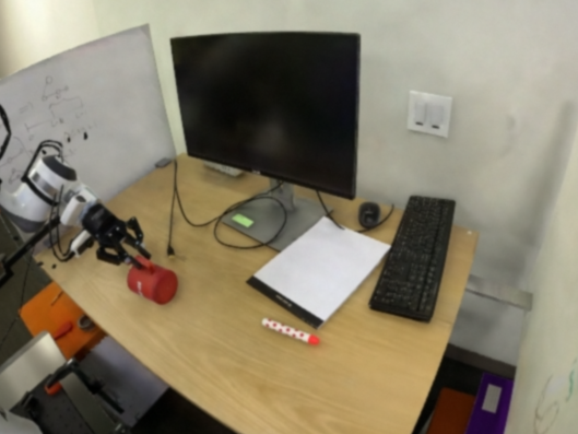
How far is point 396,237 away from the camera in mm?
878

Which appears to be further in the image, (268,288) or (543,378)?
(268,288)

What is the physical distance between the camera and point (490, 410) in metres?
0.675

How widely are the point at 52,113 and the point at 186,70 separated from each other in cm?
50.1

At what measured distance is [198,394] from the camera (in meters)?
0.603

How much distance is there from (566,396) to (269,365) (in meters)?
0.515

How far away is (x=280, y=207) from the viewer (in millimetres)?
1040

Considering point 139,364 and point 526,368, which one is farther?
point 139,364

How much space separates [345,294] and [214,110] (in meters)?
0.546

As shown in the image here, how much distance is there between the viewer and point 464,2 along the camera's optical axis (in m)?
0.656

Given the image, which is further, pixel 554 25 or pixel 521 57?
pixel 521 57

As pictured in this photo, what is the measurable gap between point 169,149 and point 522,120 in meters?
1.285

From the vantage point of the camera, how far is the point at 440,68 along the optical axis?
78.6 cm

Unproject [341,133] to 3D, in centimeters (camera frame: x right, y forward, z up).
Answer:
(10.3, 69.2, 16.5)

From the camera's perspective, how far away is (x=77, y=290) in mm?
842

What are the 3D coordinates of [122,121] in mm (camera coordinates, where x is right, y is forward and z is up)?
(-615, 1191, 347)

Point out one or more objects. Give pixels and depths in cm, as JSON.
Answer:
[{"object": "black cable", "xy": [172, 255], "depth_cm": 91.4}, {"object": "white notepad", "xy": [342, 266], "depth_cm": 82.8}, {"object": "black monitor", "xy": [254, 125], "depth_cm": 81.2}, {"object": "red mug", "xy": [145, 285], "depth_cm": 74.5}, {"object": "black keyboard", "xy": [410, 300], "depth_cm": 70.9}]

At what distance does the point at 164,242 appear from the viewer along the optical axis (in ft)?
3.198
